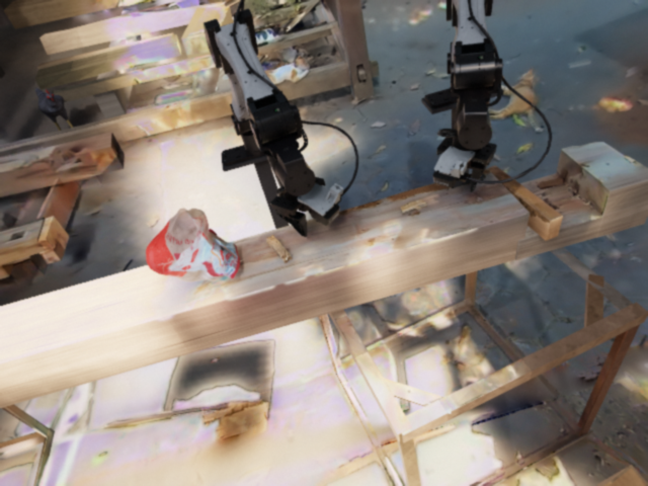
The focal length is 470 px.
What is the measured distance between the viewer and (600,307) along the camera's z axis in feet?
3.025

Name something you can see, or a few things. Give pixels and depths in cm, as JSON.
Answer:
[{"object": "brown trestle", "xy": [624, 329], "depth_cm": 89.6}]

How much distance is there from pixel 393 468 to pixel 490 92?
100.3 cm

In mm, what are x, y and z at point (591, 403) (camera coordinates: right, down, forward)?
(675, 405, 1173)

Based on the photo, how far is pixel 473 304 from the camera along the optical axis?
162.3 cm

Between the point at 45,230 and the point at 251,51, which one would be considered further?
the point at 45,230

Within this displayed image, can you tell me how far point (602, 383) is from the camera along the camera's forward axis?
1063 millimetres

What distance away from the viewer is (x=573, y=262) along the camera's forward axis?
1013 mm

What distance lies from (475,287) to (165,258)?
1023 millimetres

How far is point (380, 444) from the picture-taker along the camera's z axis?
4.379ft

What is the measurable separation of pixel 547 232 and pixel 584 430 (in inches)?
24.74

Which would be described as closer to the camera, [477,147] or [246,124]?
[477,147]

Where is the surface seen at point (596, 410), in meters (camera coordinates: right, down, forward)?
(0.682, 0.419, 1.164)

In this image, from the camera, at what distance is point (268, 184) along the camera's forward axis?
1.360 meters

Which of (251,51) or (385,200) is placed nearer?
(251,51)

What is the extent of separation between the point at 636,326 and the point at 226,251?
0.832 m

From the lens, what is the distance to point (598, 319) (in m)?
0.904

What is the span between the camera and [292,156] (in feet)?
2.572
